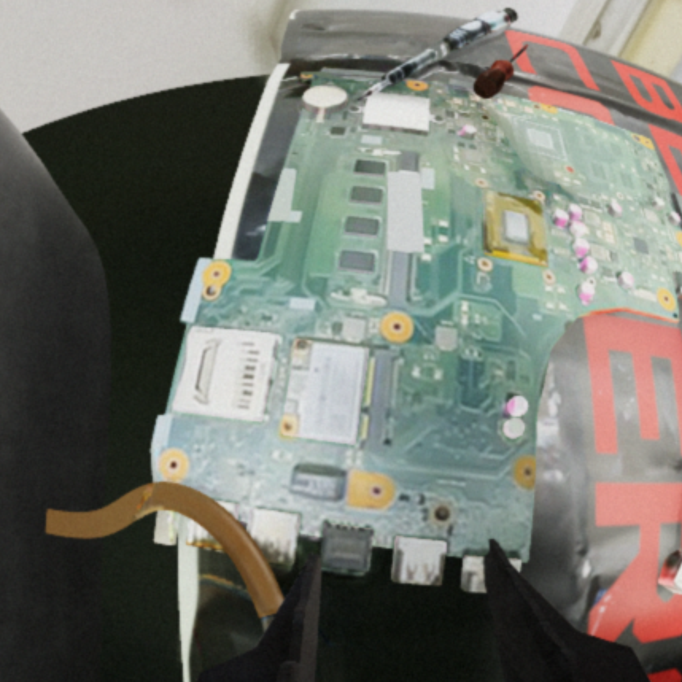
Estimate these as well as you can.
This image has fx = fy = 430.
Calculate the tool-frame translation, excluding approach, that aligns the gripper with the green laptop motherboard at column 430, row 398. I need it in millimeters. In the end effector's frame, pointing the fingers straight at the green laptop motherboard at column 430, row 398 calls for a shift of 13 millimeters to the right and 13 millimeters up.
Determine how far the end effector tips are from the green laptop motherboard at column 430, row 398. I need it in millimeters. Roughly 57 millimeters.
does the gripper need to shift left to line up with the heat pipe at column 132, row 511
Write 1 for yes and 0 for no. 1
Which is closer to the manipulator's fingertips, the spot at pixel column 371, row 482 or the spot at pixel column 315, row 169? The spot at pixel column 371, row 482, it's closer.
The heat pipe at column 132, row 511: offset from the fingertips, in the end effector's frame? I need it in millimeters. It's 73 millimeters to the left, 12 millimeters down and 28 millimeters forward in the gripper's frame.
